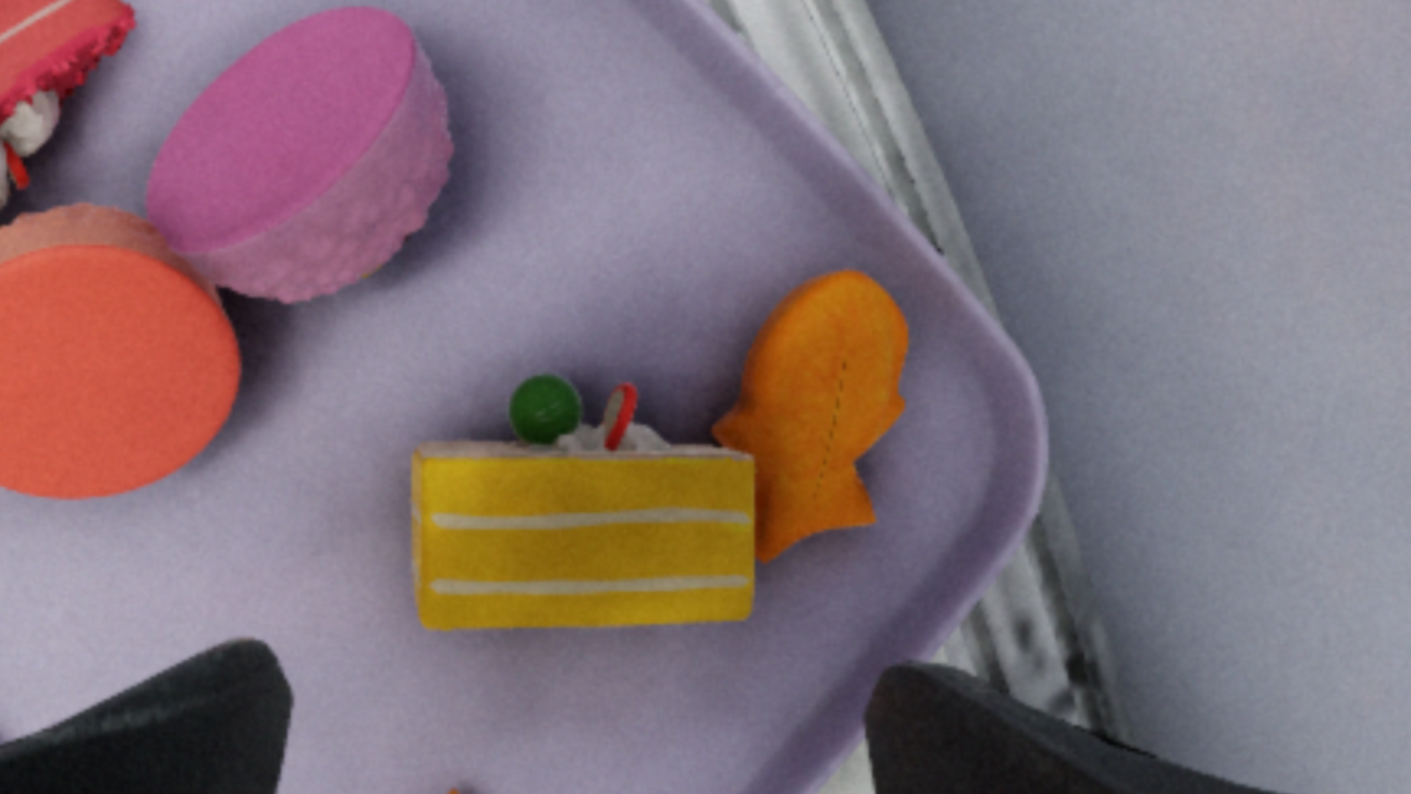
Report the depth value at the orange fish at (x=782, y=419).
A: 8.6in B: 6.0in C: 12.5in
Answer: A
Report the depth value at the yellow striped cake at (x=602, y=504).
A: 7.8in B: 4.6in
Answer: A
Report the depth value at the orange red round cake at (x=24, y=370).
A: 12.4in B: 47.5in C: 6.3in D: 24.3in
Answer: C
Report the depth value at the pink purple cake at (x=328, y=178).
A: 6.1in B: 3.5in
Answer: A
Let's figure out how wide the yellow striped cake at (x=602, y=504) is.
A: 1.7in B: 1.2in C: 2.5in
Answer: A
